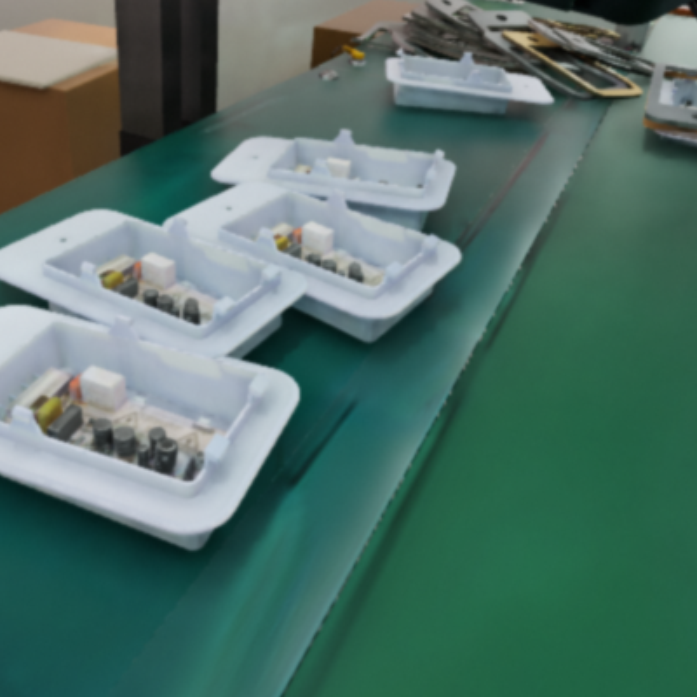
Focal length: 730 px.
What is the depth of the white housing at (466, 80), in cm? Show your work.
Actual size ≈ 18.1 cm
Edge pixels: (387, 74), (547, 88)
Size in the image = √((547 - 387)² + (88 - 74)²) = 161 px
Depth = focal length · actual size / size in the image = 730 · 18.1 / 161 = 82.1 cm
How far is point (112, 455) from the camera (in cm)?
31.7
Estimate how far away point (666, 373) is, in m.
0.415
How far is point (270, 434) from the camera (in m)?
0.305
